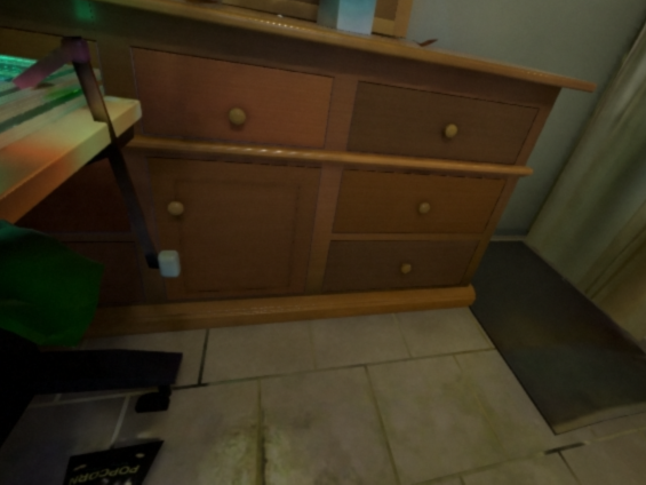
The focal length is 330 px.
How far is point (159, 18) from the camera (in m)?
0.620
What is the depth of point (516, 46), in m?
1.285
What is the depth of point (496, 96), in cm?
88.6
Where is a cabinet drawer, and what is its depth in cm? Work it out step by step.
Position in the image: (196, 108)
Opposite edges: (222, 139), (232, 61)
Size in the image = √((232 − 222)² + (139 − 61)²) = 79 px
Physical size ≈ 17.2 cm
Distance from the camera = focal length × physical size / size in the image = 330 × 17.2 / 79 = 71.8 cm
